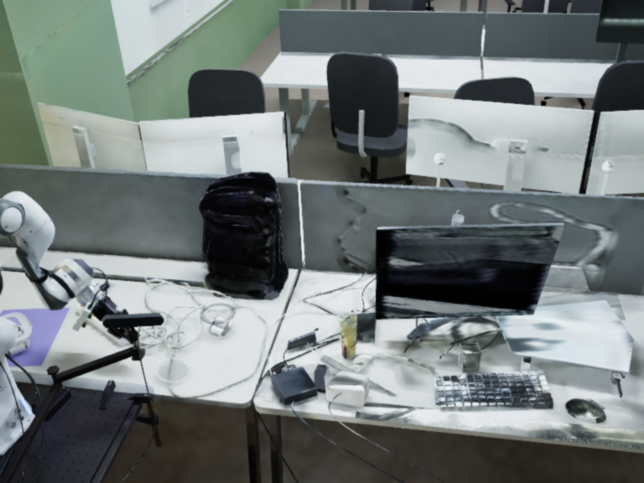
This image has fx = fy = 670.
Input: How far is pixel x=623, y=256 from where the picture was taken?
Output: 251 cm
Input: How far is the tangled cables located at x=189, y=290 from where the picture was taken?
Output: 266 cm
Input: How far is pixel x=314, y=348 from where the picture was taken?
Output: 237 cm
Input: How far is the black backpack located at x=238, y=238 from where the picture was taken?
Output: 258 cm
